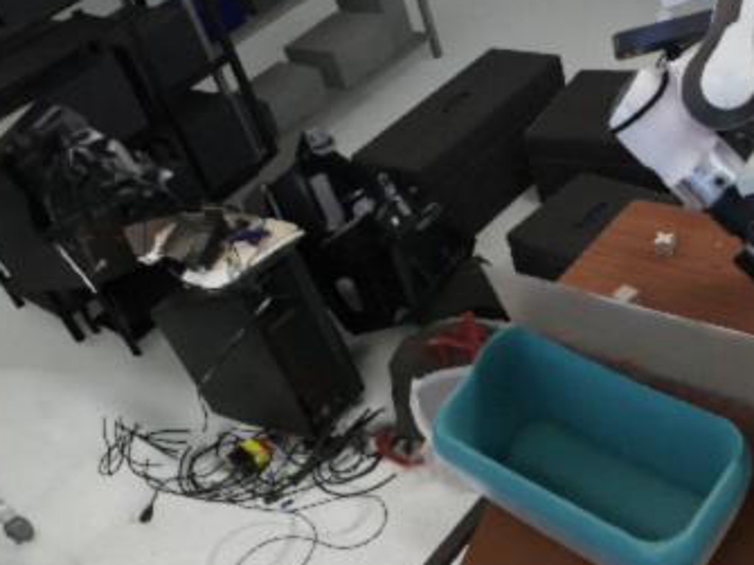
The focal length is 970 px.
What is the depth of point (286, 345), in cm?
227.8
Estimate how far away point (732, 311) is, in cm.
131.3
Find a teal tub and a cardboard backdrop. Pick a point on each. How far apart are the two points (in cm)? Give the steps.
Teal tub: at (658, 500), depth ≈ 127.9 cm
Cardboard backdrop: at (741, 379), depth ≈ 112.3 cm
Gap in the image plane ≈ 17.7 cm
Depth gap = 127.9 - 112.3 = 15.6 cm
Total distance = √(gap in the image plane² + depth gap²) = √(17.7² + 15.6²) = 23.6 cm
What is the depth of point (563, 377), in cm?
135.3
